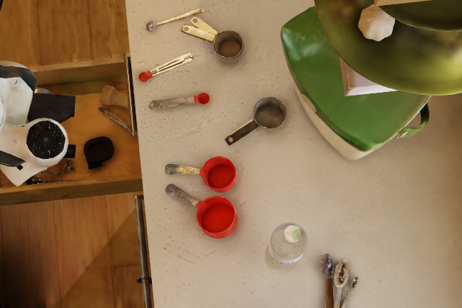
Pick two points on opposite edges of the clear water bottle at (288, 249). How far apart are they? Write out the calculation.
Actual span ≈ 6.1 cm
Opposite edges: (269, 240), (301, 256)
Span in pixels = √((301 − 269)² + (256 − 240)²) = 36 px
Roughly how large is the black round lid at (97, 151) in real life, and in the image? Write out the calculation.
Actual span ≈ 6.3 cm
Opposite edges: (85, 156), (114, 147)
Span in pixels = √((114 − 85)² + (156 − 147)²) = 30 px
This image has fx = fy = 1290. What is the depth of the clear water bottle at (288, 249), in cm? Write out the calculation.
Distance = focal length × actual span ÷ span in pixels = 1290 × 6.1 ÷ 36 = 218.6 cm
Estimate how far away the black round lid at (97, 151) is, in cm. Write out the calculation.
Distance = focal length × actual span ÷ span in pixels = 1290 × 6.3 ÷ 30 = 270.9 cm
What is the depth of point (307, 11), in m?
2.255
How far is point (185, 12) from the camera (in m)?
2.499
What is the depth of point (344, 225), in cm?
238.0
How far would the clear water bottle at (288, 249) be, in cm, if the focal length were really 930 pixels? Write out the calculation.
Distance = focal length × actual span ÷ span in pixels = 930 × 6.1 ÷ 36 = 157.6 cm
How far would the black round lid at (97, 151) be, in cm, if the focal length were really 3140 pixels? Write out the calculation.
Distance = focal length × actual span ÷ span in pixels = 3140 × 6.3 ÷ 30 = 659.4 cm
